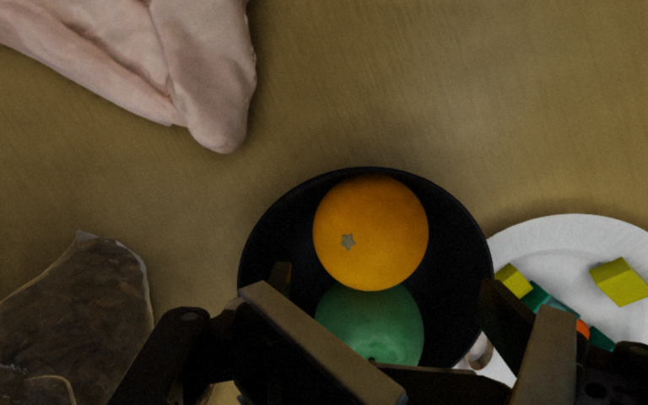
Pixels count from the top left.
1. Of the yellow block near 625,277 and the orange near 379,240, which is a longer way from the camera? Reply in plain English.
Farther: the yellow block
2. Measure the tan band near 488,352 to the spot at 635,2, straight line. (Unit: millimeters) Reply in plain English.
About 290 millimetres apart.
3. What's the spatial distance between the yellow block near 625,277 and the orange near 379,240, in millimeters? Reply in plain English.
They're about 218 millimetres apart.
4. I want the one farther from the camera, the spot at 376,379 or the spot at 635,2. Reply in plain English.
It would be the spot at 635,2.
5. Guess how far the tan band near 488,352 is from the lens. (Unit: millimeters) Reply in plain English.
About 303 millimetres from the camera.
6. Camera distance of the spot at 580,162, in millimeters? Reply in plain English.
Approximately 270 millimetres.
